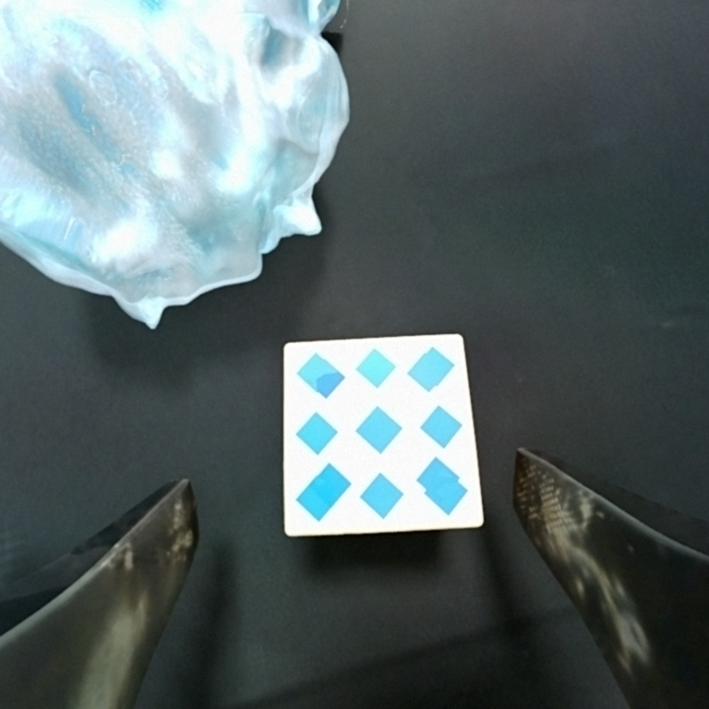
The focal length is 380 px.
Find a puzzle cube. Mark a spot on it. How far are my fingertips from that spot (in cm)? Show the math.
Where the fingertips would meet: at (358, 487), depth ≈ 11.8 cm
Puzzle cube: at (382, 474), depth ≈ 10.7 cm
Forward = object depth - fingertip depth = 10.7 - 11.8 = -1.1 cm
Right of the fingertips ≈ 0.7 cm
Down from the fingertips ≈ -0.7 cm
Straight-line distance = √(forward² + right² + down²) = √((-1.1)² + 0.7² + (-0.7)²) = 1.5 cm
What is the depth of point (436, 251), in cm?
18.4
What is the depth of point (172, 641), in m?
0.148
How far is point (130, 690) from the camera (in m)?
0.079
